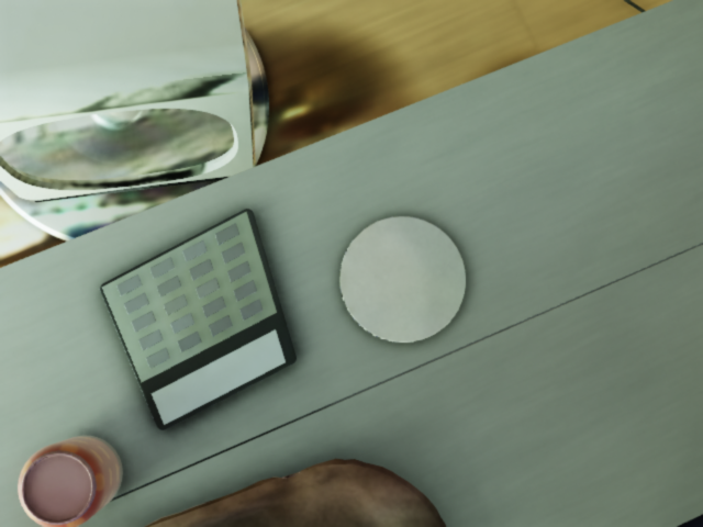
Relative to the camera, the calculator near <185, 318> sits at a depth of 89.7 centimeters.
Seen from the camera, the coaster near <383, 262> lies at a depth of 92.7 centimeters.
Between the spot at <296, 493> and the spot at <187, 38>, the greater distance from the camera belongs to the spot at <187, 38>.
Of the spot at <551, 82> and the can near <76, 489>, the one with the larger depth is the spot at <551, 82>.
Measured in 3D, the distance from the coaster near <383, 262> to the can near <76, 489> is 33.3 centimeters.
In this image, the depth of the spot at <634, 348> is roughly 94.7 centimeters.
